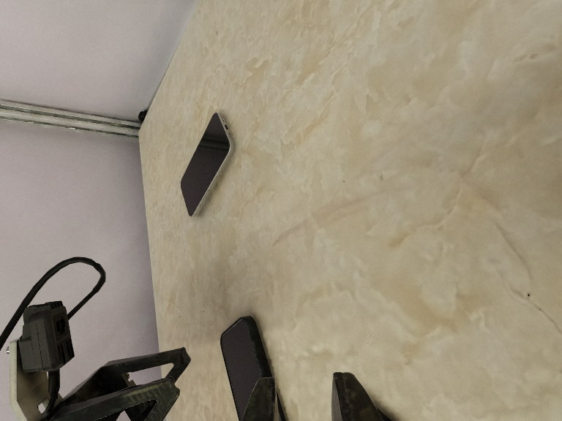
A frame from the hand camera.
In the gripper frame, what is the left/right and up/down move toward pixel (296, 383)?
The sideways and vertical offset from the gripper's axis to pixel (296, 383) is 1.0 cm to the right and 20.5 cm down.

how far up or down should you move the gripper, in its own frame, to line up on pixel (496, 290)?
For the arm to point straight at pixel (496, 290), its up/down shift in the tool frame is 4.0 cm down.

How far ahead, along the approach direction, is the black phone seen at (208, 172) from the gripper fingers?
About 37.9 cm along the axis.

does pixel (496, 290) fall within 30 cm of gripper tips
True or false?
true

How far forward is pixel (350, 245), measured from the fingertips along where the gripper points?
Roughly 17.3 cm.

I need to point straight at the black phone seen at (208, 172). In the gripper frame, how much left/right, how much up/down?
You'd move 9.5 cm to the left and 8.4 cm down.

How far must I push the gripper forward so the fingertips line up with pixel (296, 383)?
Looks like 15.7 cm.

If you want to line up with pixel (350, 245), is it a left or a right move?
Easy: right.

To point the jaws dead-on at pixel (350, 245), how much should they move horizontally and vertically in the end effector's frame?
The in-plane displacement from the gripper axis to pixel (350, 245) amounts to 5.1 cm to the right and 6.5 cm down.

